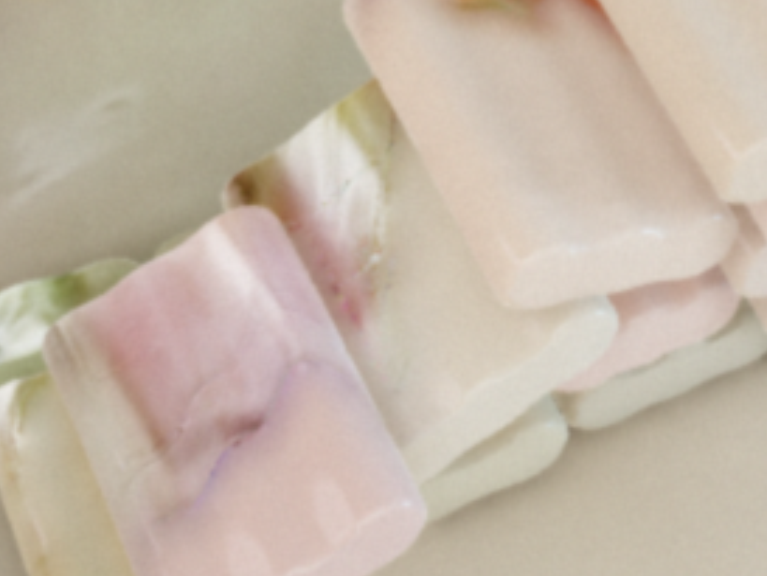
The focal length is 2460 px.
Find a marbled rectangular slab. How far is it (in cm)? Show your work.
Position in the image: (279, 450)
Endpoints: (104, 497), (356, 371)
Span in the image = √((356 − 104)² + (497 − 371)²) = 282 px
Real span ≈ 10.4 cm
Distance = focal length × real span / span in the image = 2460 × 10.4 / 282 = 90.7 cm
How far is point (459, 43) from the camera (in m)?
0.950
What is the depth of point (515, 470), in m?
0.959
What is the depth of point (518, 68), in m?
0.947
